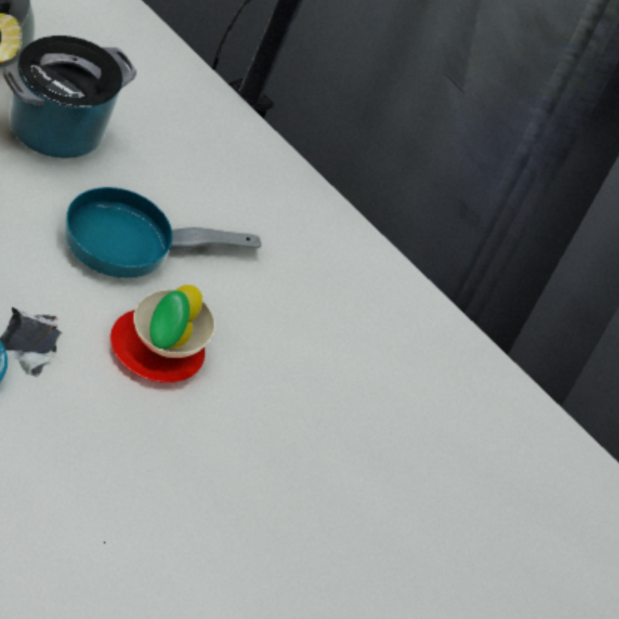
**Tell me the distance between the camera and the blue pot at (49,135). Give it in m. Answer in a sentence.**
The estimated depth of the blue pot at (49,135) from the camera is 1.91 m.

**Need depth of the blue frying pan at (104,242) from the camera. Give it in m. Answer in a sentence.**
The camera is separated from the blue frying pan at (104,242) by 1.87 m.

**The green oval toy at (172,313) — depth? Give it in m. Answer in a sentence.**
Along the camera's viewing axis, the green oval toy at (172,313) is 1.76 m out.

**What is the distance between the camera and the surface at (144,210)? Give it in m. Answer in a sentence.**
The surface at (144,210) sits 1.91 m from the camera.

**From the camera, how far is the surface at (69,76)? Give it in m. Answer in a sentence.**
Relative to the camera, the surface at (69,76) sits at a depth of 1.89 m.

